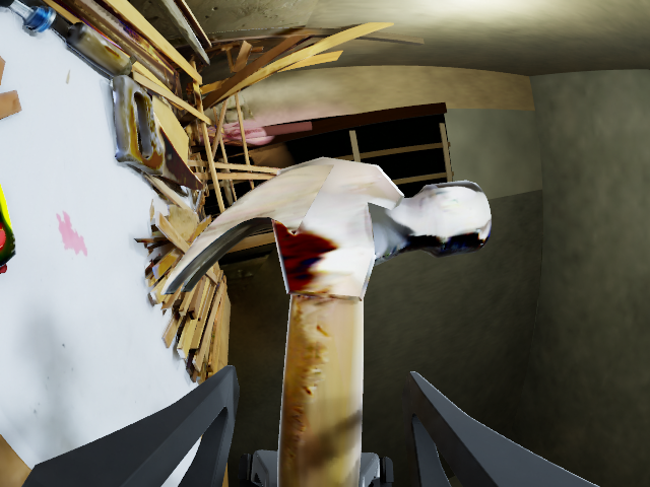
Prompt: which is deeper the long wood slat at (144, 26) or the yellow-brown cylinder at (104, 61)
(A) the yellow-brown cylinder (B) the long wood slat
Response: B

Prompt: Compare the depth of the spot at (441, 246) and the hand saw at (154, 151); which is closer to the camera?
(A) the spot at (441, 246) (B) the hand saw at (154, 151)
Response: A

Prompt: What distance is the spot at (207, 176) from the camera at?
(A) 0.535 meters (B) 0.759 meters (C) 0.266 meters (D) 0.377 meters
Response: B

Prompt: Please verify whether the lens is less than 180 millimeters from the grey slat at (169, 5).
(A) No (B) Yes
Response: A

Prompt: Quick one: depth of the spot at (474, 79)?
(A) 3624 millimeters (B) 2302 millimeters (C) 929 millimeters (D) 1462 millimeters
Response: D

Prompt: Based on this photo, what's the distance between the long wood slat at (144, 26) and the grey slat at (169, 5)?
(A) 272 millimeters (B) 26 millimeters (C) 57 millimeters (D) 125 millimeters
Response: C

